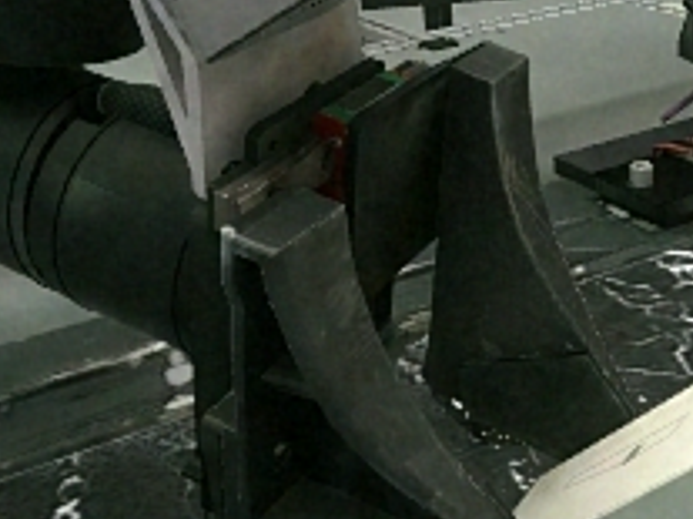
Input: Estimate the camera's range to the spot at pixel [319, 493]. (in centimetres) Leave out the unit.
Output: 24.0
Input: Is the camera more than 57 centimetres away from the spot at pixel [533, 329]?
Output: No
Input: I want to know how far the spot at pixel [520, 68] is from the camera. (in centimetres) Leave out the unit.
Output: 25.8
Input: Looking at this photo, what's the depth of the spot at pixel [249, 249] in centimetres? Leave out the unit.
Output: 19.0
